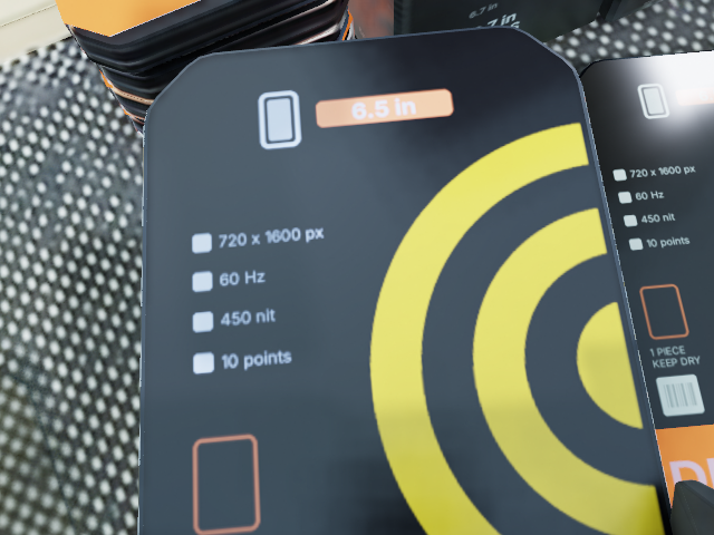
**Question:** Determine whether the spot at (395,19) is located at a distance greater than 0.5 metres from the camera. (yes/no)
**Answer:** No

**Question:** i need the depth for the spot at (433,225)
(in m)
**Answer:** 0.129 metres

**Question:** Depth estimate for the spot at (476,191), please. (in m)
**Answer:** 0.131 metres

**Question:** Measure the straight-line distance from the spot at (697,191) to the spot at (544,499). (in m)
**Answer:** 0.131 metres

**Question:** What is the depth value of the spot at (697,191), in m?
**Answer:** 0.207 metres

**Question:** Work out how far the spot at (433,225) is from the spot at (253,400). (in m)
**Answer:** 0.044 metres

